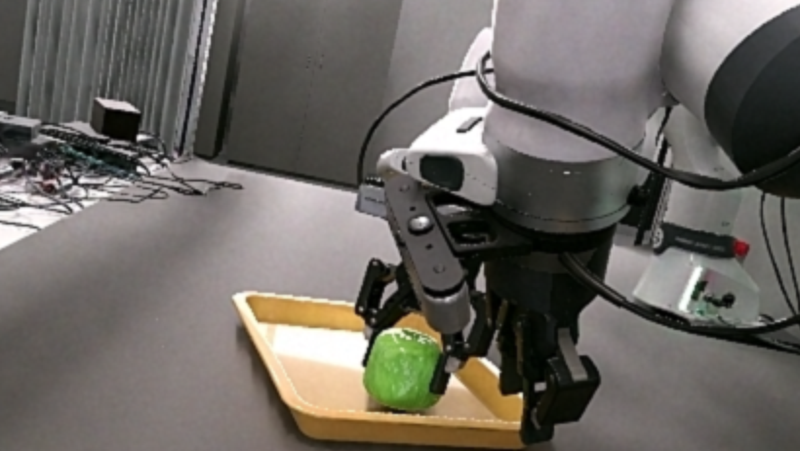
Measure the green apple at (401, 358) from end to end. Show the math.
Real span ≈ 7.7 cm
Edges: (401, 328), (401, 409)
Span in the image = 409 - 328 = 81 px
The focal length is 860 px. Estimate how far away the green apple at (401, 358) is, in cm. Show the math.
Distance from the camera = focal length × real span / span in the image = 860 × 7.7 / 81 = 81.8 cm
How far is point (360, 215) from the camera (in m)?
1.834
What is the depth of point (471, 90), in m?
0.801
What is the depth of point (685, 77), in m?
0.427
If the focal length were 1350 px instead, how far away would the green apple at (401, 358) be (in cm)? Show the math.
Distance from the camera = focal length × real span / span in the image = 1350 × 7.7 / 81 = 128.3 cm
